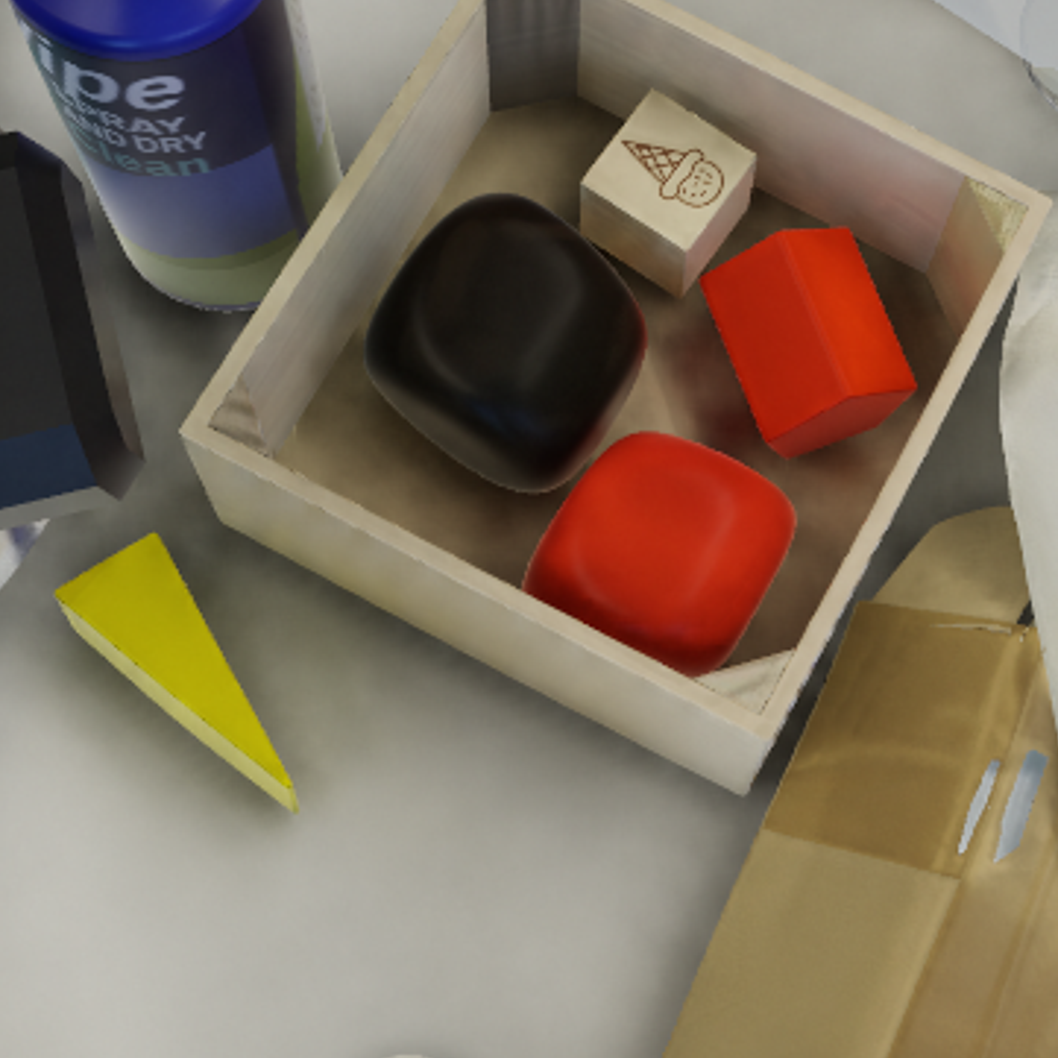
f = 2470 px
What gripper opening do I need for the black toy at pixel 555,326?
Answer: Around 5cm, I'd say.
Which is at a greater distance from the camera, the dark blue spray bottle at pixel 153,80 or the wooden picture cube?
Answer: The wooden picture cube lies farther out.
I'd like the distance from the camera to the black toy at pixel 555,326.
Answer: 51cm.
